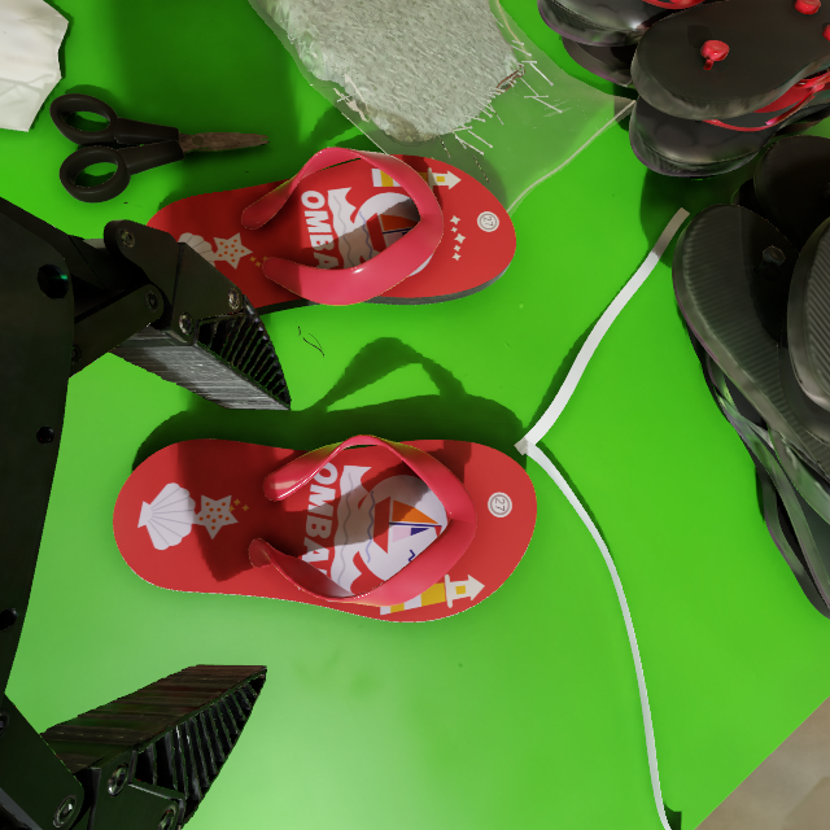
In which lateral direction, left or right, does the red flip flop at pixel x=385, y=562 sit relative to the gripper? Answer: I'm going with right.
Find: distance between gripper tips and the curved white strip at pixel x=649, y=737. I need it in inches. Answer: That's about 7.9 inches.
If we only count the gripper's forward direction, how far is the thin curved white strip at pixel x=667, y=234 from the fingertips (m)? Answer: It's 0.097 metres.
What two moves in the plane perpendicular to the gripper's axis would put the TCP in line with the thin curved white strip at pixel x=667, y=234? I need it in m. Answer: To line the gripper up with the thin curved white strip at pixel x=667, y=234 in its own frame, it should move 0.197 metres to the right and 0.177 metres up.
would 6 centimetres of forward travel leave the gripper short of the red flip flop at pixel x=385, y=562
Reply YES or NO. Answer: NO
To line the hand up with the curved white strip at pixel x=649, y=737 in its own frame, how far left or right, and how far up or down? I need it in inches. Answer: Move the gripper 6.2 inches to the right and 3.7 inches down.
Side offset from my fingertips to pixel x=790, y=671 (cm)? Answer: It's 24.0 centimetres to the right.
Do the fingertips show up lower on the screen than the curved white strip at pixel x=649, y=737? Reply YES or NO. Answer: NO.
